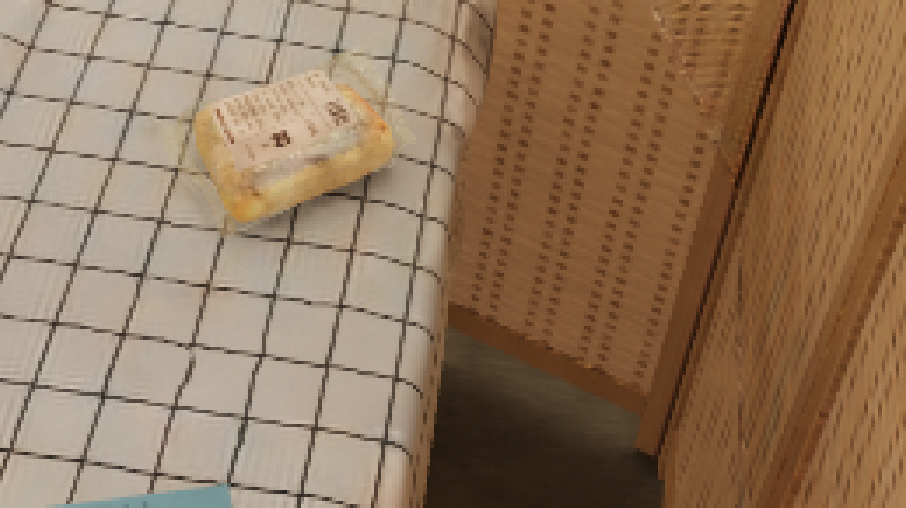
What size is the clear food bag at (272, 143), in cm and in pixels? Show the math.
True size ≈ 13.6 cm
Edges: (192, 179), (391, 90)
Apparent size = √((391 - 192)² + (179 - 90)²) = 218 px
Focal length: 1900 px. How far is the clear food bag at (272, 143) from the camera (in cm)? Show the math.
Distance = focal length · true size / apparent size = 1900 · 13.6 / 218 = 118.5 cm
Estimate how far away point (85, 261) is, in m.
1.09
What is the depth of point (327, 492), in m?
0.99
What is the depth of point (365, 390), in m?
1.05
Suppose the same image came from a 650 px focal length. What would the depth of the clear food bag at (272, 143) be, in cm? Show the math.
Distance = focal length · true size / apparent size = 650 · 13.6 / 218 = 40.6 cm
